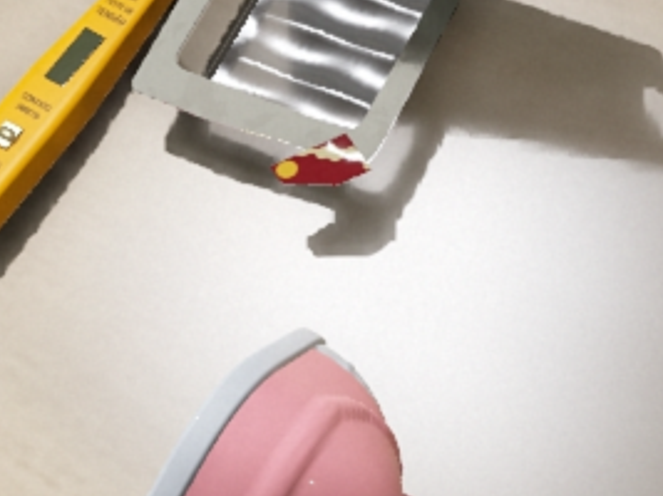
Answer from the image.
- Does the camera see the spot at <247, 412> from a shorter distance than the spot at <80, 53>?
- Yep.
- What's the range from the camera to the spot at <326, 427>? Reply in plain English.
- The depth is 278 millimeters.
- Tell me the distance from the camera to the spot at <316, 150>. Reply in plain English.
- Approximately 415 millimeters.
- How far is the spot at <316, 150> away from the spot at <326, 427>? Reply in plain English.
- 146 millimeters
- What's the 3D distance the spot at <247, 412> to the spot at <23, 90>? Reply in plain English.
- Roughly 195 millimeters in a straight line.
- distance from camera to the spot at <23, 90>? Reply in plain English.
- Roughly 446 millimeters from the viewpoint.
